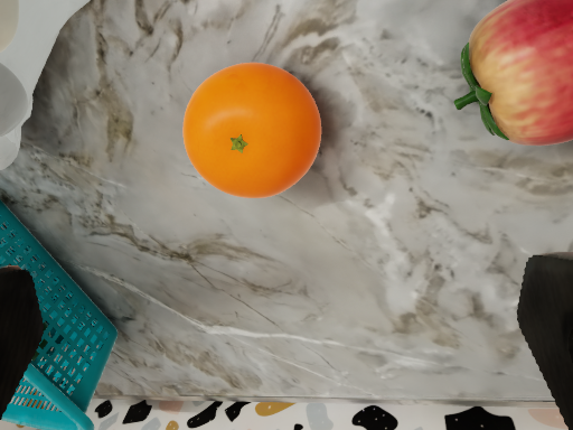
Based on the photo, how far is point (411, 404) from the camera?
0.41 m

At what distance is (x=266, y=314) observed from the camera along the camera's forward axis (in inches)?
15.14

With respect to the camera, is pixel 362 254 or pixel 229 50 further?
pixel 362 254

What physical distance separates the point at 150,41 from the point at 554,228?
0.25 meters

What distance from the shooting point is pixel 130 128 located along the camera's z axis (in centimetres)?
30.6

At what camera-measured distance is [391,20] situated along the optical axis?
0.20m

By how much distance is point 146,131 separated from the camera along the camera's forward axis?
30.3 centimetres

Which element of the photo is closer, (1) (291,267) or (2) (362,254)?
(2) (362,254)

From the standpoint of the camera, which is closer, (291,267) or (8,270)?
(8,270)

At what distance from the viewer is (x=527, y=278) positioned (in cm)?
6.8

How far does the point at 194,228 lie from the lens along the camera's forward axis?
34.9 cm

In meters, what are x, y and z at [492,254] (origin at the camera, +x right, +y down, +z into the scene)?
(0.123, 0.024, 0.262)

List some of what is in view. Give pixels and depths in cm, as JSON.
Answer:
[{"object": "large orange", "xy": [257, 125], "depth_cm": 20.8}]

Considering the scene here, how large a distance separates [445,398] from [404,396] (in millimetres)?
36

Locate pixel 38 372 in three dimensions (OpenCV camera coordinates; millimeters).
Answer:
(-222, 141, 393)

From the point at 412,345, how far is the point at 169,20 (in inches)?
11.09

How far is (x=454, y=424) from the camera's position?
0.39 metres

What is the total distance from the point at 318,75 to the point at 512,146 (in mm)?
104
